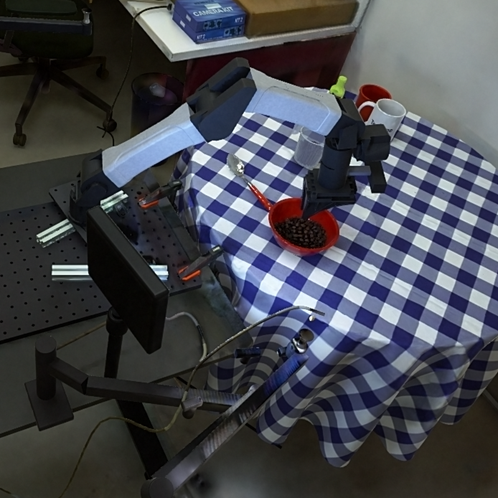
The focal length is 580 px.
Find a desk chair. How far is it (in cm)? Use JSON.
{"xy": [22, 45], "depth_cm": 229.9}
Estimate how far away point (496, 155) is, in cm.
177.7
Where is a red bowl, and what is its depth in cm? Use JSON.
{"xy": [276, 214], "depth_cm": 134.3}
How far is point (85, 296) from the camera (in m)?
1.11
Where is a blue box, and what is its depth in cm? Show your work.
Location: (200, 11)
Edge pixels: (180, 16), (238, 6)
Apparent size = √((238 − 180)² + (16 − 6)²) = 59 px
Physical size ≈ 20.2 cm
Distance = focal length × physical size / apparent size = 580 × 20.2 / 59 = 198.6 cm
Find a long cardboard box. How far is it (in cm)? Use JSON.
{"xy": [287, 2], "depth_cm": 197.2}
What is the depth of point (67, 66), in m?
2.71
